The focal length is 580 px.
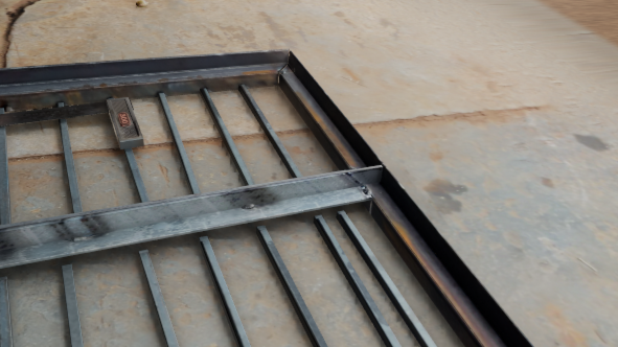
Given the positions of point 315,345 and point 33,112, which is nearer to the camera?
point 315,345

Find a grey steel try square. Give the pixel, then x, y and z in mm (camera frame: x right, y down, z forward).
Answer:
[132,130], at (-260, -64, 857)

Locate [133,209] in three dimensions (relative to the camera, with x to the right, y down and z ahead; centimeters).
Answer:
(-20.6, 4.2, 68.2)

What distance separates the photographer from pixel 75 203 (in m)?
0.738

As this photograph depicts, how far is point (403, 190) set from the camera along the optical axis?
2.540 ft

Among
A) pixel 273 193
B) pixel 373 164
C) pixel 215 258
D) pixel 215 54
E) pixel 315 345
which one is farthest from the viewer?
pixel 215 54

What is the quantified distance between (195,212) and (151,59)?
1.200ft

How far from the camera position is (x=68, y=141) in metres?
0.838

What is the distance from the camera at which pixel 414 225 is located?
29.88 inches

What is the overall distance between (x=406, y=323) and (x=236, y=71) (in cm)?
56.2

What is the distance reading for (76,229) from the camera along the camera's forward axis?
2.179ft

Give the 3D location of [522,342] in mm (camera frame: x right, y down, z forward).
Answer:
(221, 175, 601)

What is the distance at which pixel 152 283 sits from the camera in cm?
65.0

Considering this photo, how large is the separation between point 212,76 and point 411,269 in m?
0.495

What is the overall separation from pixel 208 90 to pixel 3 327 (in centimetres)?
54.1

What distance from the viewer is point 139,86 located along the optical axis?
3.141 ft

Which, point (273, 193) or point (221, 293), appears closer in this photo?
point (221, 293)

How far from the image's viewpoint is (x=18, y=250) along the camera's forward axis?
2.105ft
